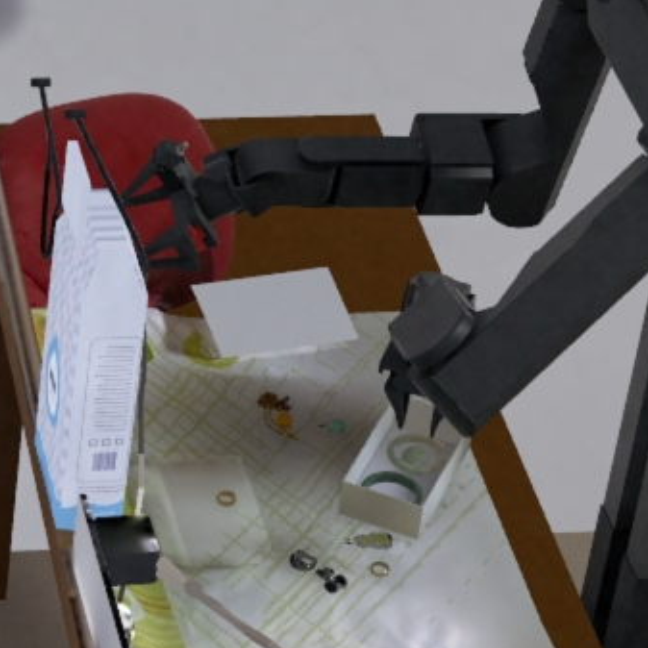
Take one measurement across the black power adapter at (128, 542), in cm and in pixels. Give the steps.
Actual span: about 7.2 cm
Opposite edges: (121, 515), (139, 584)
Span in the image = sqrt((139 - 121)^2 + (584 - 515)^2) = 71 px
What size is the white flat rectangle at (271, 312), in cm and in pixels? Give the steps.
Actual span: about 17.1 cm
Opposite edges: (207, 321), (344, 302)
Span in the image = sqrt((344 - 207)^2 + (321 - 302)^2) = 138 px
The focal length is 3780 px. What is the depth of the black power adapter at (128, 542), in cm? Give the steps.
Depth = focal length * actual span / span in the image = 3780 * 7.2 / 71 = 383.3 cm
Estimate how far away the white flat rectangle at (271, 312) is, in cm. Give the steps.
Depth = focal length * actual span / span in the image = 3780 * 17.1 / 138 = 468.4 cm
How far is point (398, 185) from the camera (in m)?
4.432
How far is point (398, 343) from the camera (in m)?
3.976
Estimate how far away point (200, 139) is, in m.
4.727
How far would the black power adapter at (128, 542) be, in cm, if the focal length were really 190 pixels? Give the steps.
Depth = focal length * actual span / span in the image = 190 * 7.2 / 71 = 19.3 cm
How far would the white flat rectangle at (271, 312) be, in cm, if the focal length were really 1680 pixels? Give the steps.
Depth = focal length * actual span / span in the image = 1680 * 17.1 / 138 = 208.2 cm
